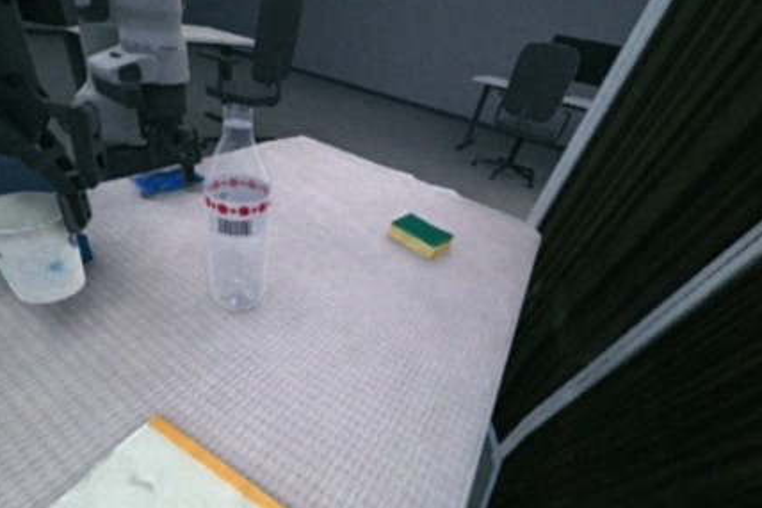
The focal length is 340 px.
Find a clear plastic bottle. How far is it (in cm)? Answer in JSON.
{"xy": [241, 218], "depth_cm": 33.1}
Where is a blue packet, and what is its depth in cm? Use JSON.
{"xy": [148, 182], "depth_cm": 57.8}
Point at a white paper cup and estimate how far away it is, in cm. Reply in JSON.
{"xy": [24, 218], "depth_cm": 30.5}
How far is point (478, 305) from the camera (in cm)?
49.9
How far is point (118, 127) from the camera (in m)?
0.714
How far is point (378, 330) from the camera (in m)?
0.425
